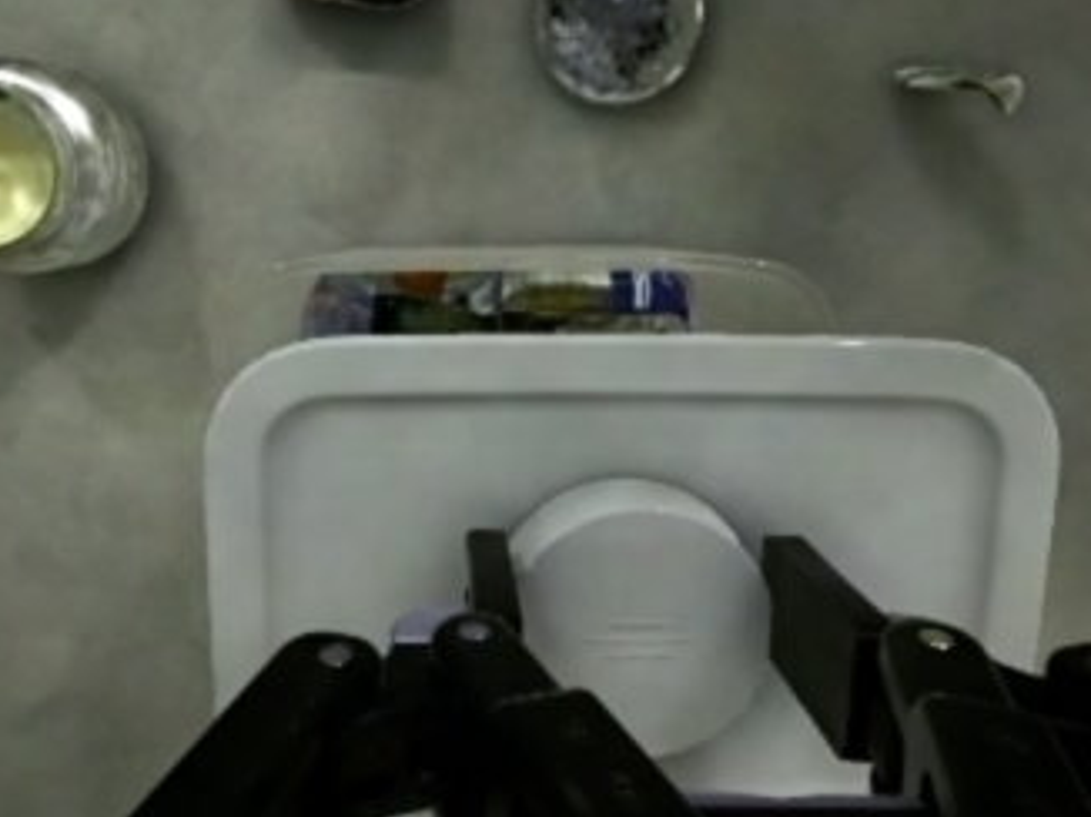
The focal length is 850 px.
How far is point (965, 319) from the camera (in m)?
0.357
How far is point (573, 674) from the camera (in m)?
0.156
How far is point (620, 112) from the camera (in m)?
0.345
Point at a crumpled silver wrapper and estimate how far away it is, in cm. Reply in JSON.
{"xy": [992, 82], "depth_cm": 30.4}
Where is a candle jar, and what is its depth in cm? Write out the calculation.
Location: (15, 128)
Edge pixels: (20, 56), (20, 274)
Span in the image = 274 − 56 = 218 px
Physical span ≈ 7.9 cm
Distance from the camera = focal length × physical span ÷ span in the image = 850 × 7.9 ÷ 218 = 30.8 cm
